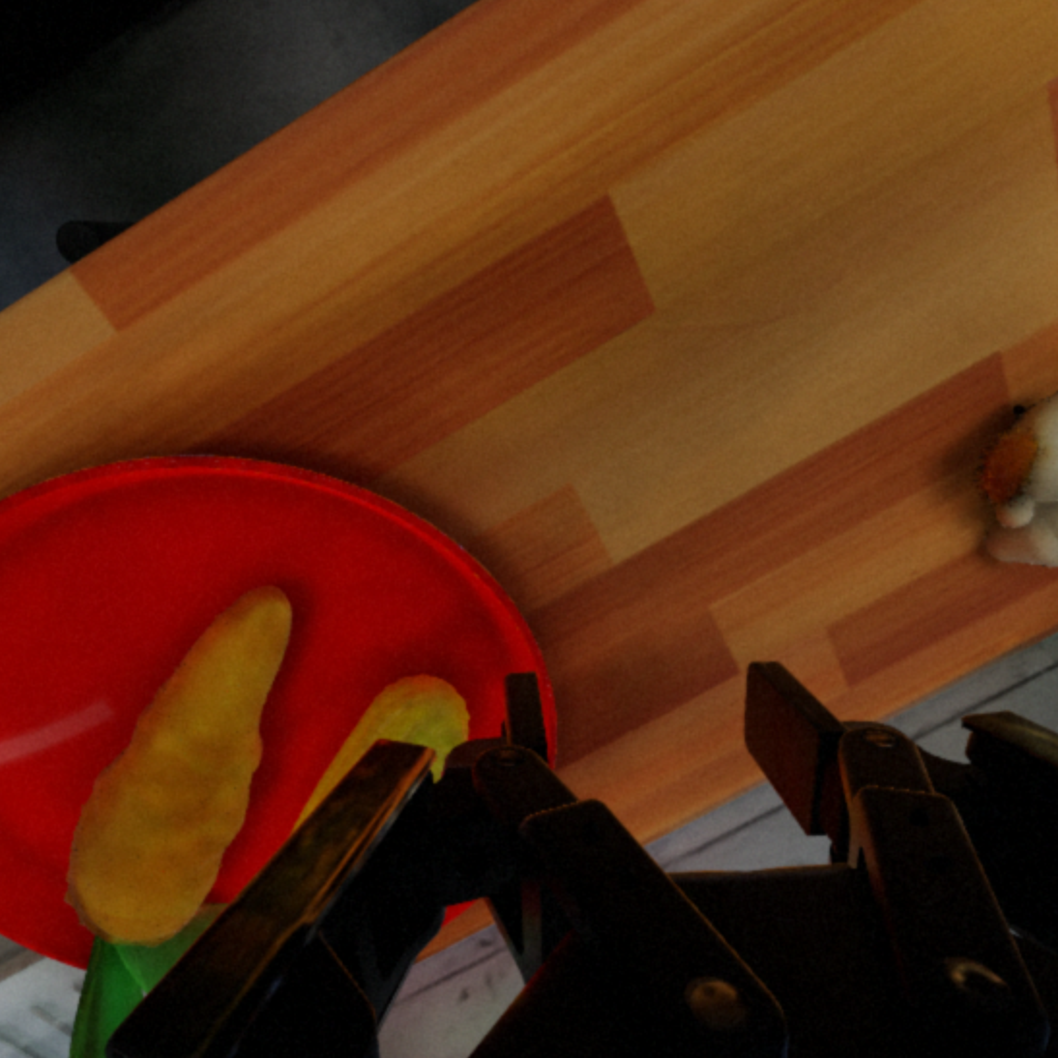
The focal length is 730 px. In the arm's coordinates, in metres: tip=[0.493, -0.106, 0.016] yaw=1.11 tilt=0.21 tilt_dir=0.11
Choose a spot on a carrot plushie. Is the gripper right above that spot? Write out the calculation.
Carrot plushie: at (151, 821)
Where the gripper would land: (581, 592)
Gap right in the image ≈ -0.121 m
Gap up in the image ≈ -0.032 m
Image right, in the arm's axes = (cos(yaw), sin(yaw)) = (cos(1.11), sin(1.11)) = (0.445, 0.896)
Image up, in the arm's axes = (-sin(yaw), cos(yaw)) = (-0.896, 0.445)
Move = gap right × image right + gap up × image up = -0.121 × (0.445, 0.896) + (-0.032) × (-0.896, 0.445) = (-0.025, -0.123) m
Goal = tip + move = (0.493, -0.106) + (-0.025, -0.123) = (0.468, -0.229) m
Length of the move = √((-0.025)² + (-0.123)²) = 0.126 m
Lined up (within 0.02 m)? 0.126 ≥ 0.02, so no
